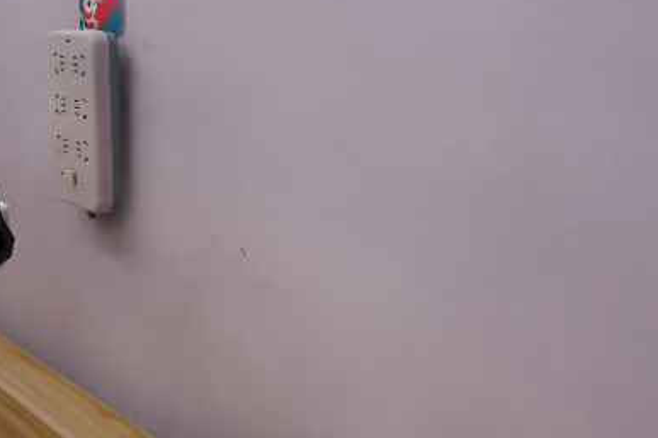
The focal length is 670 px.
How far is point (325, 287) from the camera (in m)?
0.518
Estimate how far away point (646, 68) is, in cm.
36.5
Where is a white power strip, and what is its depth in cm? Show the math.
Position in the image: (90, 124)
Edges: (82, 30), (87, 213)
Size in the image = √((87 - 82)² + (213 - 30)²) = 183 px
Physical size ≈ 17.6 cm
Distance from the camera = focal length × physical size / size in the image = 670 × 17.6 / 183 = 64.4 cm
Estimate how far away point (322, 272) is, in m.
0.519
